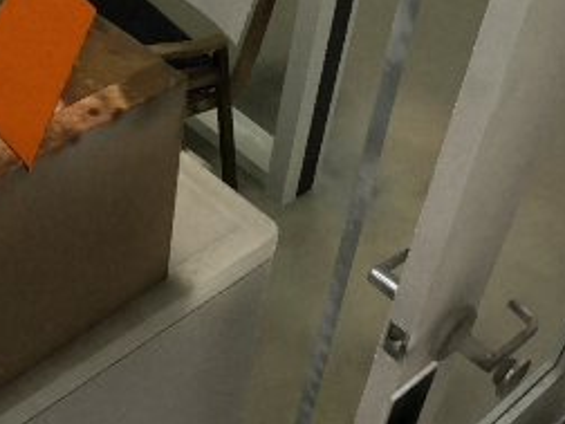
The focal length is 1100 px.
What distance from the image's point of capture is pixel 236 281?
0.72 m

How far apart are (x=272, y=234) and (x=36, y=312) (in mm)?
187

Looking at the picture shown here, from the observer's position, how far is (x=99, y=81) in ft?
1.86

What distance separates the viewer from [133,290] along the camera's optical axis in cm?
66.1

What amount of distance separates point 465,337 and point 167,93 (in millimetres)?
921

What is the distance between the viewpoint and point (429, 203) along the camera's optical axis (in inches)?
49.37

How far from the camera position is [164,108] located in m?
0.58

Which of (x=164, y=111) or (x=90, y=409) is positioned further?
(x=90, y=409)

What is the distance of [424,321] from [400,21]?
0.79 meters

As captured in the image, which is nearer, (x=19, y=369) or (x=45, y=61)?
(x=45, y=61)

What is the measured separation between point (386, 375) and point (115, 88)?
95.7cm

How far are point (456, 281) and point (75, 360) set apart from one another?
81.9 centimetres

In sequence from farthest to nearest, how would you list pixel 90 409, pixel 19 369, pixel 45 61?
pixel 90 409, pixel 19 369, pixel 45 61

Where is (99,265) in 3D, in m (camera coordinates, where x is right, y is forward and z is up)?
(-0.102, 0.616, -0.030)

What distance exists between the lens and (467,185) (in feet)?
3.94

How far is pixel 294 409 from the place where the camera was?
2545 mm

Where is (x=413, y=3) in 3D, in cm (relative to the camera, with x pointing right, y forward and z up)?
(7.4, 62.4, 11.8)

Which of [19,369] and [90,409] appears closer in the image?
[19,369]

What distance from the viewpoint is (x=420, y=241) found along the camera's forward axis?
1.29m

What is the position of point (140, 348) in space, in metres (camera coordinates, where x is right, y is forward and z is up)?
(-0.087, 0.672, -0.083)

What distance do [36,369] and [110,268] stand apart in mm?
70

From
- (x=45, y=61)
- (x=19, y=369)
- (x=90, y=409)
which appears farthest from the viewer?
(x=90, y=409)

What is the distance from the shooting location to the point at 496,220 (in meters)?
1.36
